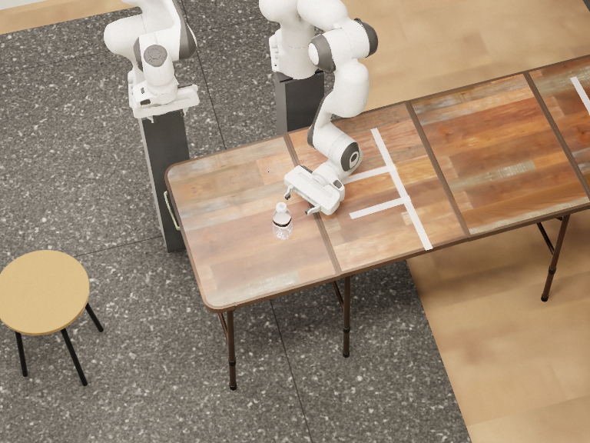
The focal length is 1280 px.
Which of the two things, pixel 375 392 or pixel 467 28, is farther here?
pixel 467 28

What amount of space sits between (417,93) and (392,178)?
46.56 inches

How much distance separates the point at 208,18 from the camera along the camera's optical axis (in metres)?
5.653

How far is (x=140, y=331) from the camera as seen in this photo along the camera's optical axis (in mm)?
4786

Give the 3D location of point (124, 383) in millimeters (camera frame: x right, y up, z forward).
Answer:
(-618, -587, 4667)

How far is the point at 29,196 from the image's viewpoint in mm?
5141

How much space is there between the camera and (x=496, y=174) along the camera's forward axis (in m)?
4.302

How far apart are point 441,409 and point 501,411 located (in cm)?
21.4

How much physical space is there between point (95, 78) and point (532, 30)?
6.230 ft

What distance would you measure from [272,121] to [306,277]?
1.368m

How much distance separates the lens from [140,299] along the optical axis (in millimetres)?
4862

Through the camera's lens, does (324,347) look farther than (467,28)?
No

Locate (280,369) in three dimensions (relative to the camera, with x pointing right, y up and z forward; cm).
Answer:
(-5.2, -53.9, 468.3)

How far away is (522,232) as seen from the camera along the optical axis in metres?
5.002

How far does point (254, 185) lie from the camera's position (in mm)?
4302

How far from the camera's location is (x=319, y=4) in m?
3.897

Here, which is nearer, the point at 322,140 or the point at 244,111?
the point at 322,140
